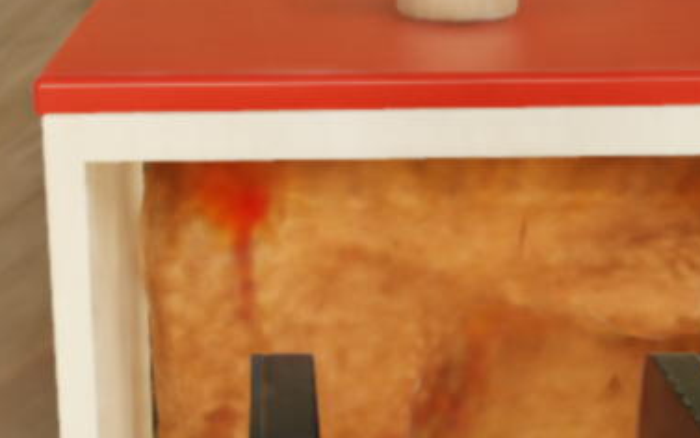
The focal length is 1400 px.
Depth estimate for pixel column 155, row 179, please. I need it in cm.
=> about 21.2 centimetres
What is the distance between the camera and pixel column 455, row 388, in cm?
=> about 21.9 centimetres
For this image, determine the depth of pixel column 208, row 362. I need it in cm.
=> about 21.7 centimetres
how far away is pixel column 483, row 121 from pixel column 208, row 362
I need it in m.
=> about 0.067 metres
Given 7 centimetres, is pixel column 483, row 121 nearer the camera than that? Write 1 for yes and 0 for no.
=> 0
